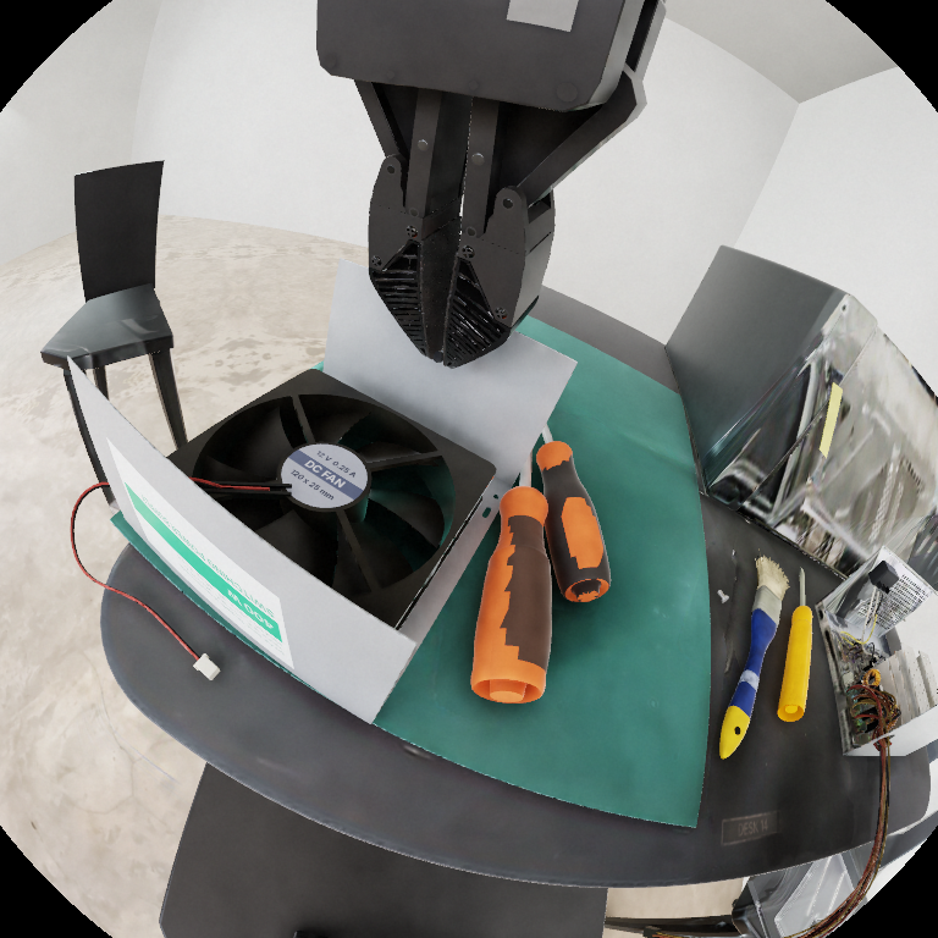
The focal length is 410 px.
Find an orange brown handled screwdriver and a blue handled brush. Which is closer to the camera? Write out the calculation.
Orange brown handled screwdriver: pixel (498, 678), depth ≈ 12.5 cm
Blue handled brush: pixel (741, 708), depth ≈ 15.6 cm
Depths: 12.5 < 15.6
Answer: orange brown handled screwdriver
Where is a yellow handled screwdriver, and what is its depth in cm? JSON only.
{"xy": [801, 650], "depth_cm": 18.6}
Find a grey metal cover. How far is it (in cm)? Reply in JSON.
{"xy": [229, 548], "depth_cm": 8.1}
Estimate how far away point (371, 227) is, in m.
0.128
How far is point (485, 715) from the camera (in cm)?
13.7
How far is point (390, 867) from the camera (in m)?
0.320
